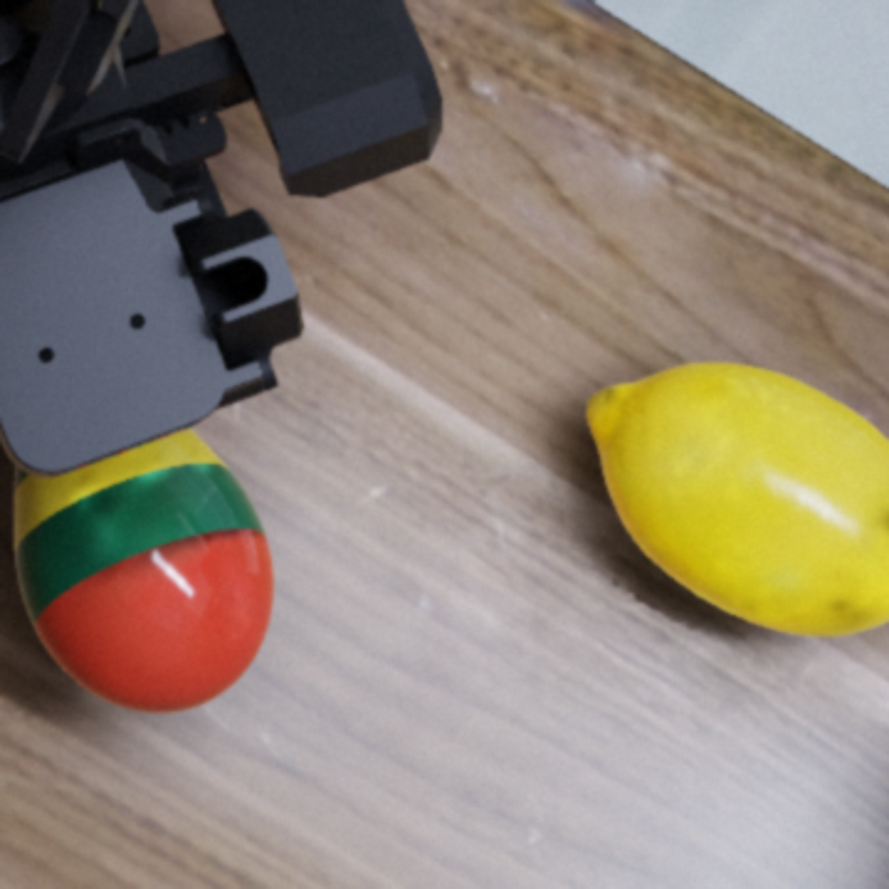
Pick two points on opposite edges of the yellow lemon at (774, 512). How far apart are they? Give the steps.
Actual span ≈ 6.9 cm
Endpoints: (730, 363), (811, 636)
Span in pixels = √((811 − 730)² + (636 − 363)²) = 285 px
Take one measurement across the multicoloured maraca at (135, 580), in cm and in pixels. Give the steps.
Actual span ≈ 5.7 cm
Endpoints: (24, 606), (269, 550)
Span in pixels = √((269 − 24)² + (606 − 550)²) = 251 px
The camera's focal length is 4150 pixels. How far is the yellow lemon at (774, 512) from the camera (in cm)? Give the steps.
Distance = focal length × actual span ÷ span in pixels = 4150 × 6.9 ÷ 285 = 100.5 cm
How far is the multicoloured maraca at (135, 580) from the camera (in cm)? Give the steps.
Distance = focal length × actual span ÷ span in pixels = 4150 × 5.7 ÷ 251 = 94.2 cm
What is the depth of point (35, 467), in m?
0.857
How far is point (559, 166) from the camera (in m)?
1.045
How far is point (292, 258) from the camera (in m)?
1.029
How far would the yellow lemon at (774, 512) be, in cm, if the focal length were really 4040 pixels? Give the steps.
Distance = focal length × actual span ÷ span in pixels = 4040 × 6.9 ÷ 285 = 97.8 cm
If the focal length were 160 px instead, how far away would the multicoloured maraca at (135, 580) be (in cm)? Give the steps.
Distance = focal length × actual span ÷ span in pixels = 160 × 5.7 ÷ 251 = 3.6 cm
